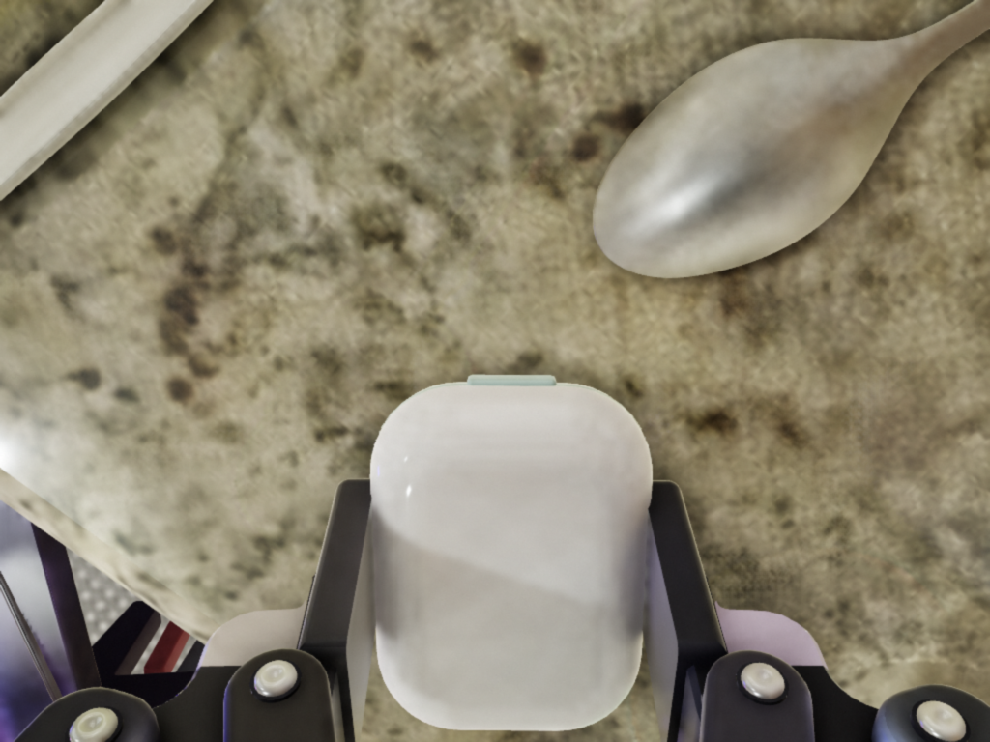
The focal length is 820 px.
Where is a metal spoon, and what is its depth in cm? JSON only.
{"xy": [753, 126], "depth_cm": 13.2}
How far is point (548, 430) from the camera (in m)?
0.121
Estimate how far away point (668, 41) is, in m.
0.140
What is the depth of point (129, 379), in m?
0.159
